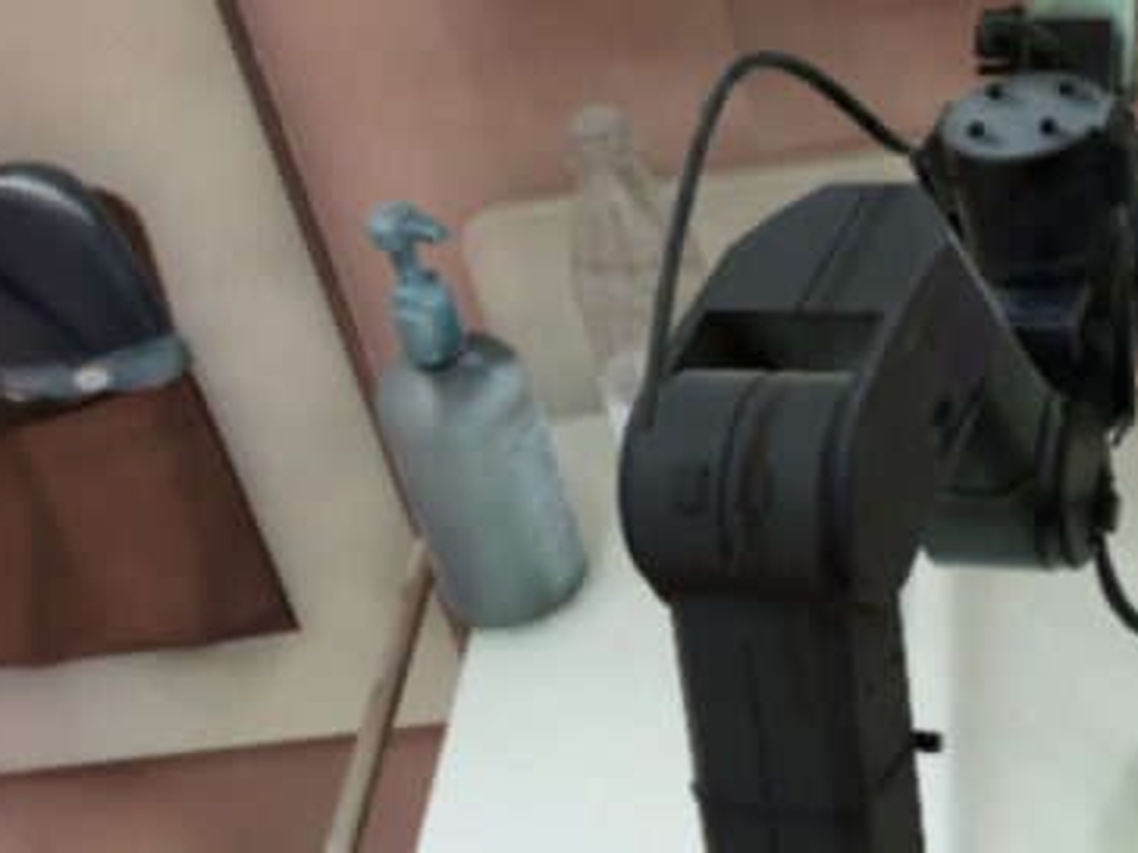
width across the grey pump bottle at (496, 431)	7.2 centimetres
